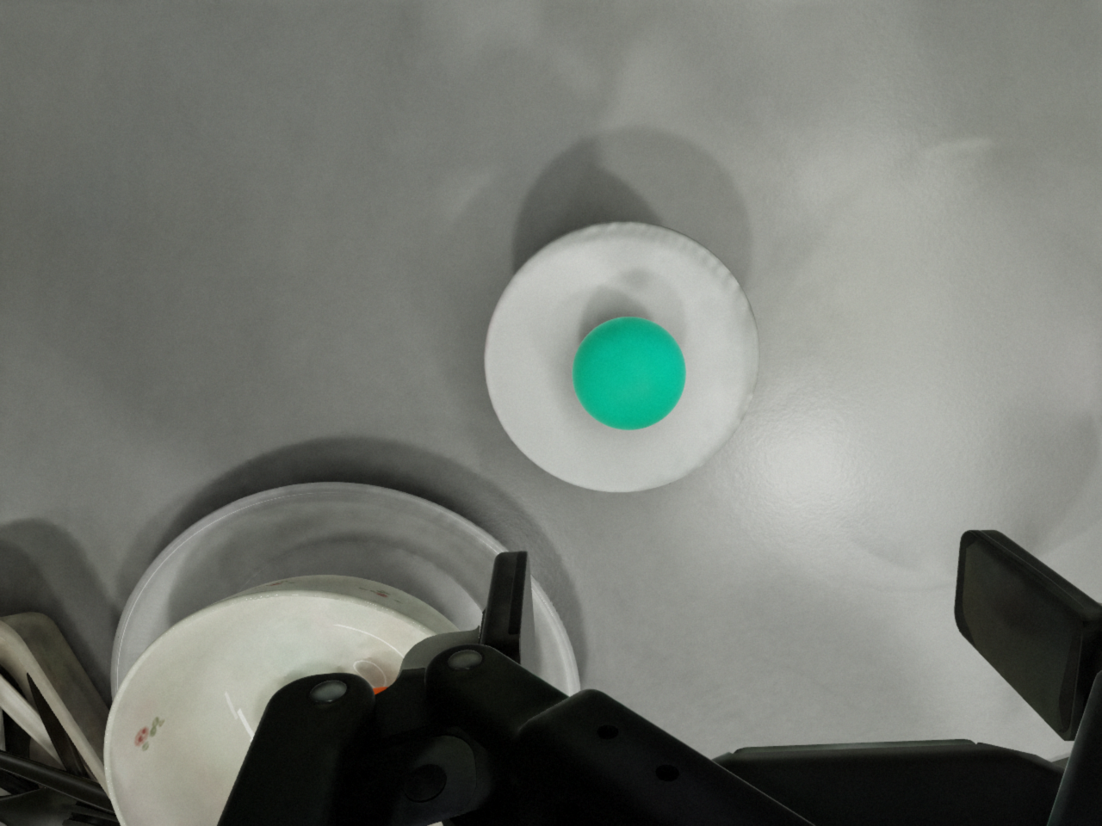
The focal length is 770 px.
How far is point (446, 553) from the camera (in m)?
0.370
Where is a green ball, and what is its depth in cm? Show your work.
Position in the image: (626, 355)
Endpoints: (571, 373), (686, 373)
Apparent span = 686 - 571 = 115 px
True span ≈ 3.9 cm
Distance from the camera = focal length * true span / apparent span = 770 * 3.9 / 115 = 26.1 cm
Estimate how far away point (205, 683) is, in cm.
36.9
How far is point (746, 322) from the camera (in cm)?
28.7
